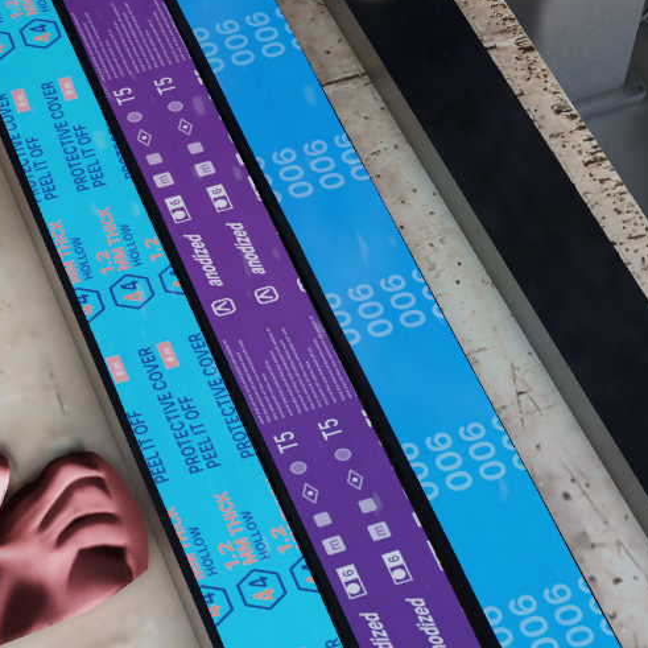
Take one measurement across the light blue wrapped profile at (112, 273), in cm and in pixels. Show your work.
True size ≈ 10.3 cm
Edge pixels: (55, 300), (166, 250)
Size in the image = √((166 − 55)² + (300 − 250)²) = 122 px
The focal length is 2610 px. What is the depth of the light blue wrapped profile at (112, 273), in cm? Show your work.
Distance from the camera = focal length × true size ÷ size in the image = 2610 × 10.3 ÷ 122 = 220.4 cm
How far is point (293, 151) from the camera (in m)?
2.29
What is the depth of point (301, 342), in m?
2.16
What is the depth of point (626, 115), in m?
3.00
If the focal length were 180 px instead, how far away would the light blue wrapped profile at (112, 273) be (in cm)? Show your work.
Distance from the camera = focal length × true size ÷ size in the image = 180 × 10.3 ÷ 122 = 15.2 cm
